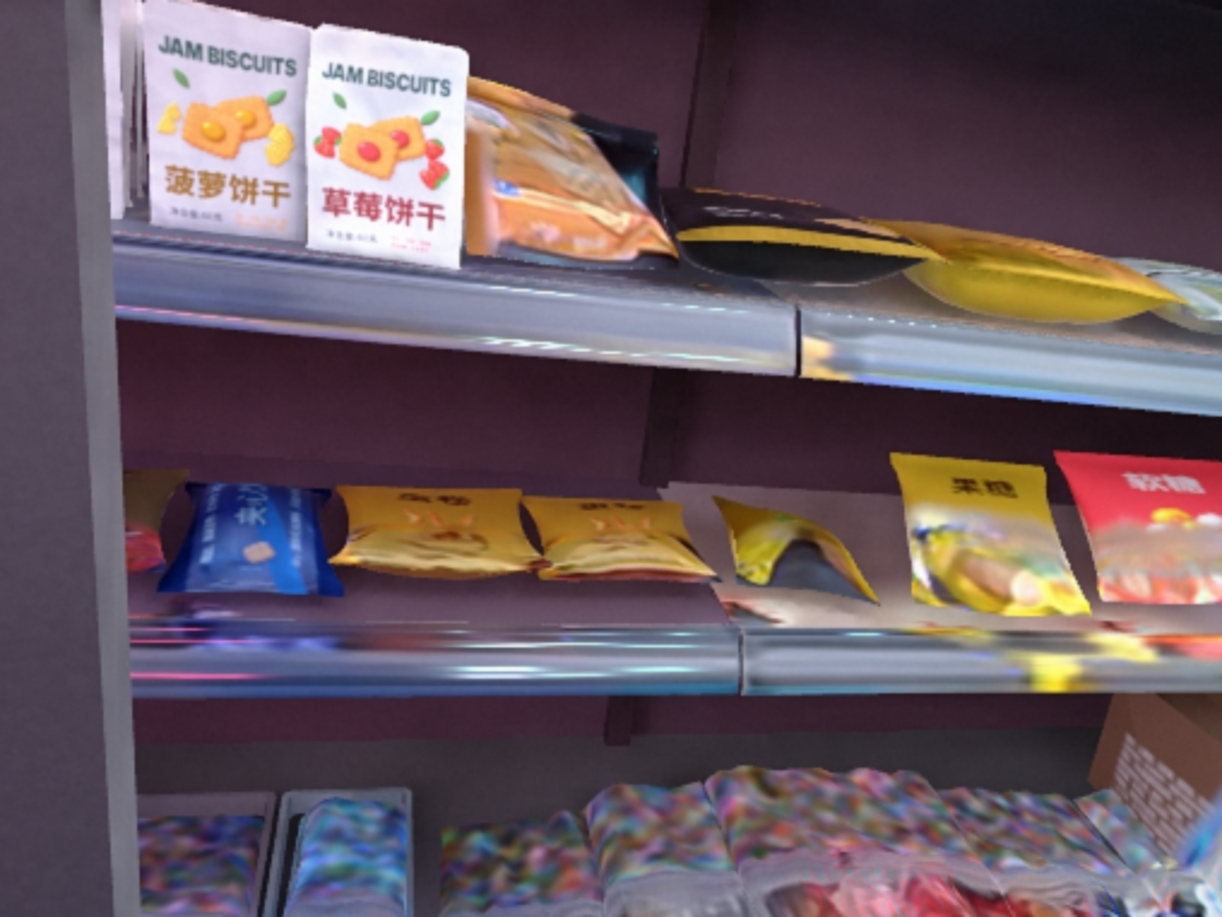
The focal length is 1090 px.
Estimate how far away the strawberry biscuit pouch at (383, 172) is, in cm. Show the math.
Actual size ≈ 14.3 cm
Edges: (381, 259), (388, 38)
Apparent size = √((388 − 381)² + (259 − 38)²) = 221 px
Depth = focal length × actual size / apparent size = 1090 × 14.3 / 221 = 70.5 cm
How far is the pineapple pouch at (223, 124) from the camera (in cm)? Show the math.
Actual size ≈ 13.6 cm
Edges: (221, 232), (227, 14)
Apparent size = √((227 − 221)² + (232 − 14)²) = 218 px
Depth = focal length × actual size / apparent size = 1090 × 13.6 / 218 = 68.0 cm
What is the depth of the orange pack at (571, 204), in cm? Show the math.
Actual size ≈ 12.2 cm
Edges: (568, 266), (577, 110)
Apparent size = √((577 − 568)² + (266 − 110)²) = 156 px
Depth = focal length × actual size / apparent size = 1090 × 12.2 / 156 = 85.2 cm
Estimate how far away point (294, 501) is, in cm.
87.3
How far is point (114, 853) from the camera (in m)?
0.428
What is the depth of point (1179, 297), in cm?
91.9
